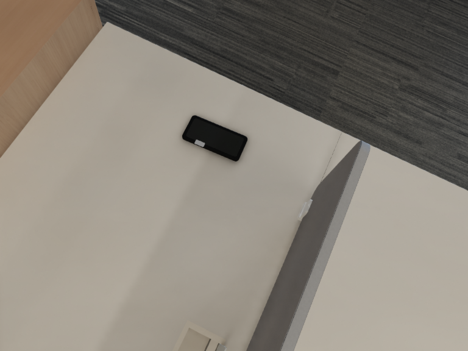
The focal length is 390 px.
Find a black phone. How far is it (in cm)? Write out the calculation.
Location: (208, 132)
Opposite edges: (187, 126), (243, 149)
Size in pixels = sqrt((243 - 187)^2 + (149 - 126)^2) = 61 px
Real size: about 15.1 cm
Distance from the camera = focal length * real size / size in pixels = 390 * 15.1 / 61 = 96.5 cm
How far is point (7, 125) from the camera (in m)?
0.887
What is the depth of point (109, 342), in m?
0.802
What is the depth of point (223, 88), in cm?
103.6
